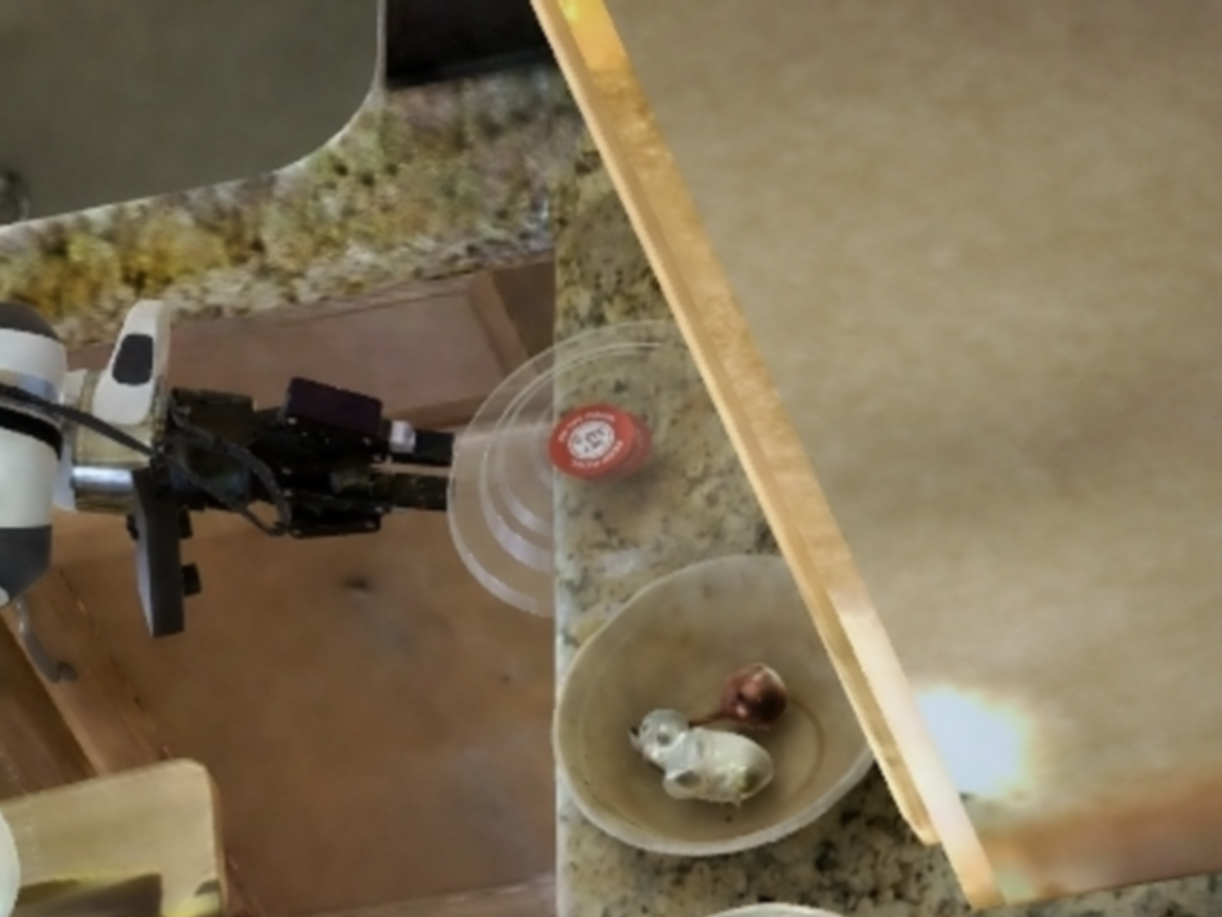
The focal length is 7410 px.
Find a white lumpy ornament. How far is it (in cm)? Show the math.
Position in the image: (736, 780)
Edges: (684, 798), (710, 730)
Span in pixels = sqrt((710 - 684)**2 + (798 - 730)**2) = 73 px
Real span ~ 4.2 cm
Distance = focal length * real span / span in pixels = 7410 * 4.2 / 73 = 426.3 cm
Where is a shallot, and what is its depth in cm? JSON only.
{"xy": [745, 684], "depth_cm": 429.9}
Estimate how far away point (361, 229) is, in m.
4.642
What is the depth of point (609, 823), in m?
4.251
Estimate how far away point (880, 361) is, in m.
3.275
